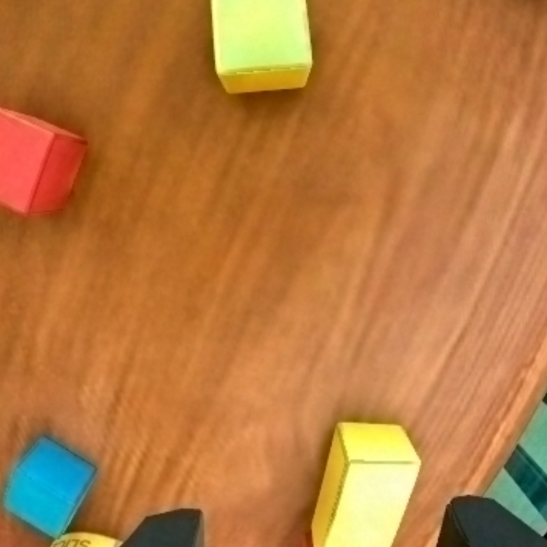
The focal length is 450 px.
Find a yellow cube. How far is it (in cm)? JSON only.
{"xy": [263, 29], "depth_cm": 12.8}
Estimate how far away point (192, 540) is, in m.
0.067
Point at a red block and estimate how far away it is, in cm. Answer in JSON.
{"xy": [36, 180], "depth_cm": 13.0}
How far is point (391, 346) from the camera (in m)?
0.163
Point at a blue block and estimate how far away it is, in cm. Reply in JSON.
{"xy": [45, 495], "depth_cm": 13.8}
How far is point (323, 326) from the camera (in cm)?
16.3
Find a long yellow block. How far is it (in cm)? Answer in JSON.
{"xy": [371, 478], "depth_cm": 13.7}
